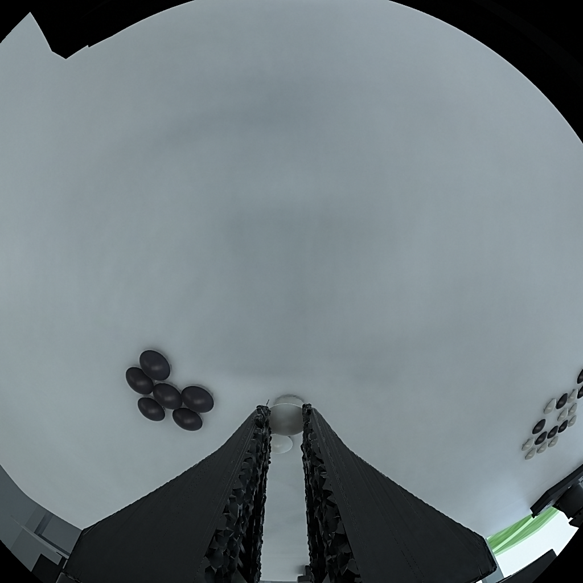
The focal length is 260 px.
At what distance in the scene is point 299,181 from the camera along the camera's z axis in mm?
98

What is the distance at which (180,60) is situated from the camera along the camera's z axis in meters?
0.080

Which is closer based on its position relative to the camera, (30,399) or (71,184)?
(71,184)

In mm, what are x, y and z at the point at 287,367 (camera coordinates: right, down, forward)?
(-2, 36, 120)

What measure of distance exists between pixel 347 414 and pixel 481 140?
0.516ft

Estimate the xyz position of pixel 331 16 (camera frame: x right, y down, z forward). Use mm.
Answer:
(19, -128, 73)

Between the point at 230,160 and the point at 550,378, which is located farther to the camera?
the point at 550,378

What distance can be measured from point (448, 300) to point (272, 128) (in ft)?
0.361

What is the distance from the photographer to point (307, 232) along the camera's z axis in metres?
0.103

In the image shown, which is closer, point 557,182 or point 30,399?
point 557,182

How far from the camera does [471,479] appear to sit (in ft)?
0.526

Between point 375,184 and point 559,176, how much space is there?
0.133 meters

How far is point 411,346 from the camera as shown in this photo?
11.8 cm

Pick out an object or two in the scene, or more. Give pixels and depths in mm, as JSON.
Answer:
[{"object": "black go stone", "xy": [200, 402], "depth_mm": 120}]

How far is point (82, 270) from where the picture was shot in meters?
0.107

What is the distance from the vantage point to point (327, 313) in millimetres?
113

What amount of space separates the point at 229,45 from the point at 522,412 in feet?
0.996

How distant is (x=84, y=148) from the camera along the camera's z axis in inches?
3.52
